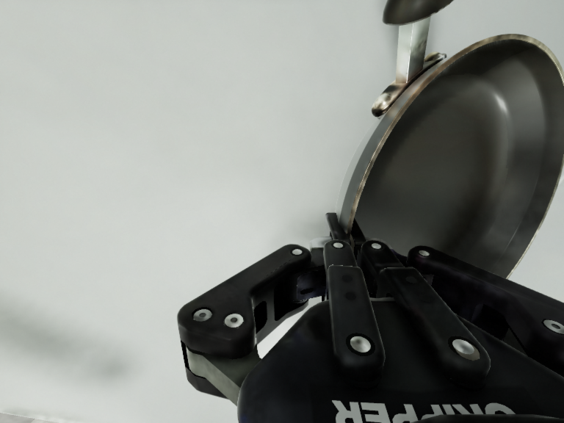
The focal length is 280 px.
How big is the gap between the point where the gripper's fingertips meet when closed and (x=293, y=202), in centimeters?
4.8

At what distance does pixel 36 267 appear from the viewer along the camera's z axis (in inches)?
6.08

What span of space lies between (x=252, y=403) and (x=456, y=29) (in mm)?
268

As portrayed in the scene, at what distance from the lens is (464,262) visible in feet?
0.366

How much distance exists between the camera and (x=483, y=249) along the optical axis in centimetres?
25.0

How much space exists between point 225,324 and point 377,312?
4.7cm

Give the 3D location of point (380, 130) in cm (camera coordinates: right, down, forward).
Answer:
(4.7, -3.8, 13.4)

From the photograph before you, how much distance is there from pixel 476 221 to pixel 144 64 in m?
0.277

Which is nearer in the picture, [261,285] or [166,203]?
[261,285]

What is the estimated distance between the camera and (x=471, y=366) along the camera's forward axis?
2.56 inches

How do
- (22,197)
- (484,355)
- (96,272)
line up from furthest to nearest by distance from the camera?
1. (96,272)
2. (22,197)
3. (484,355)

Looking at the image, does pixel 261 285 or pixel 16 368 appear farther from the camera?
pixel 16 368

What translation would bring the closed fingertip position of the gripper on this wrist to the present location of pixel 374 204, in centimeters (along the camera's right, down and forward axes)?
(2.9, -1.5, 2.1)

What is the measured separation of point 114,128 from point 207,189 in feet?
0.192

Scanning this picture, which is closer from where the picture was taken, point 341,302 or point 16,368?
point 341,302

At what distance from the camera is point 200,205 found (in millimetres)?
180

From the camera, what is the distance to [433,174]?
20.6 centimetres

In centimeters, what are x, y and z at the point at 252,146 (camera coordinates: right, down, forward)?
(-1.9, -4.1, 17.9)

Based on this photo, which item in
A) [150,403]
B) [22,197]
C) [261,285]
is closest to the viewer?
[261,285]

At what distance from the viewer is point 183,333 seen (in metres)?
0.082

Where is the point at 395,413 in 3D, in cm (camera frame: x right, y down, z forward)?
(2.4, 4.4, 6.1)

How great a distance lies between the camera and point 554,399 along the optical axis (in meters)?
0.064

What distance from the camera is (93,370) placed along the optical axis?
0.627 feet

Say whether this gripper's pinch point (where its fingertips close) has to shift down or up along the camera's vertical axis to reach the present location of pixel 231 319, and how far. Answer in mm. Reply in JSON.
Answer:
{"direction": "down", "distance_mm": 21}

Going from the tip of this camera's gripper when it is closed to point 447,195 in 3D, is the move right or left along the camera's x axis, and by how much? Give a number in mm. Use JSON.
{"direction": "right", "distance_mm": 97}

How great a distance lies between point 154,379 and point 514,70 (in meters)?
0.326

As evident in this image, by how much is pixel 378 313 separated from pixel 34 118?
0.169 m
